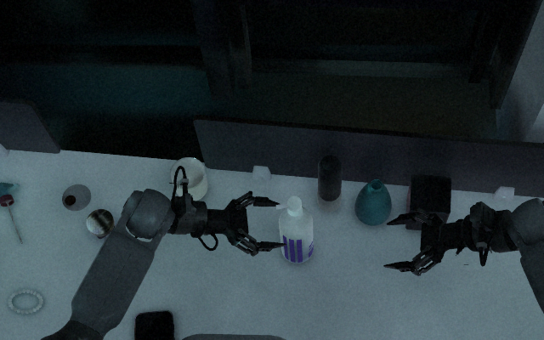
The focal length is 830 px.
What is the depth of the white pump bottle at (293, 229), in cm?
171.0
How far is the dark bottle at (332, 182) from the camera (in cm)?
176.4
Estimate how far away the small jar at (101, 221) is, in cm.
183.8
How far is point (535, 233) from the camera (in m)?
1.406
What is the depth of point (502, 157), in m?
1.722
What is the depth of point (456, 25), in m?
2.259
